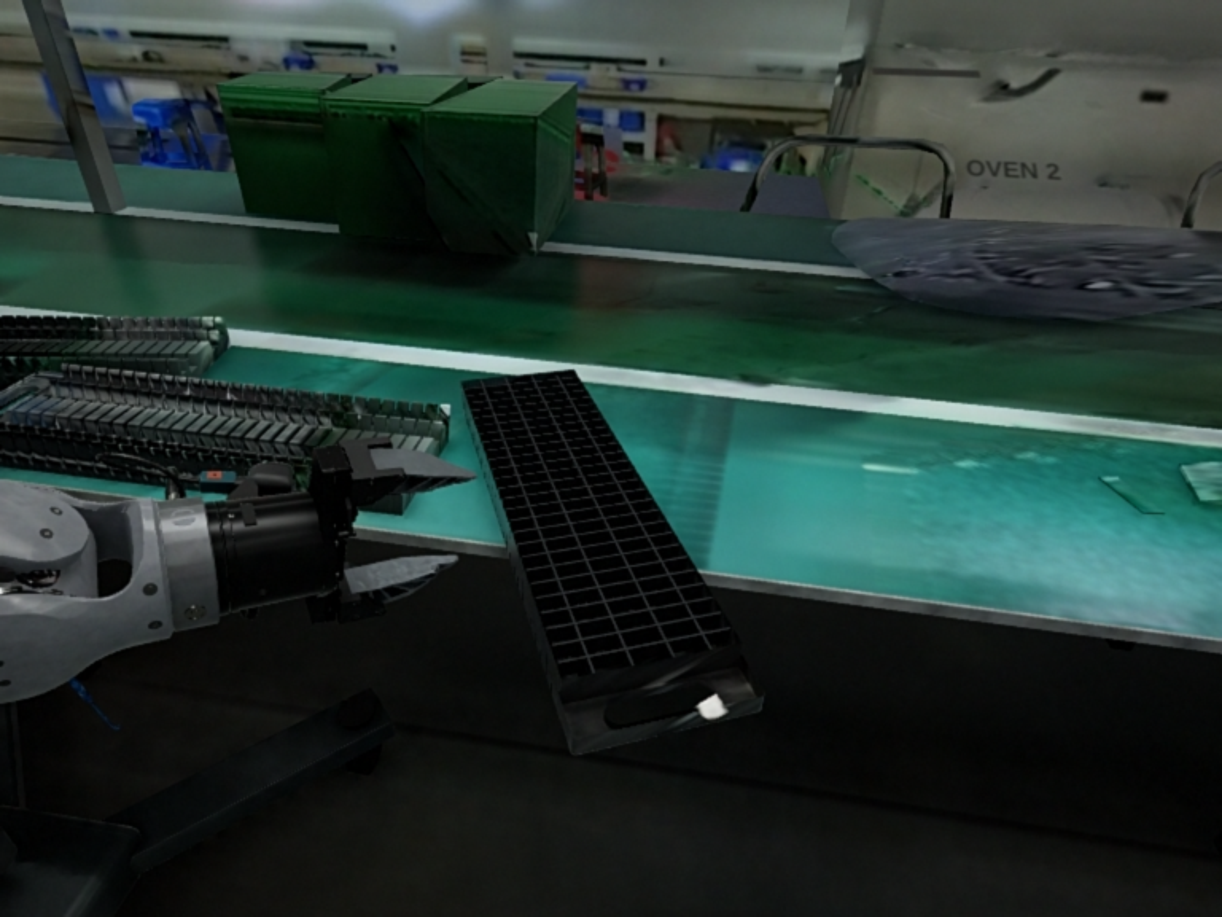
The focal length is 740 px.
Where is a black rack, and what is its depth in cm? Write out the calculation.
Pixel: (603, 540)
Opposite edges: (515, 575), (671, 527)
Size in the image = sqrt((671 - 515)**2 + (575 - 527)**2) = 163 px
True size ~ 13.2 cm
Depth = focal length * true size / size in the image = 740 * 13.2 / 163 = 59.9 cm
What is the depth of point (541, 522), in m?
0.60
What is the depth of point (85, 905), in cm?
91.5
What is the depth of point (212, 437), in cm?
69.8
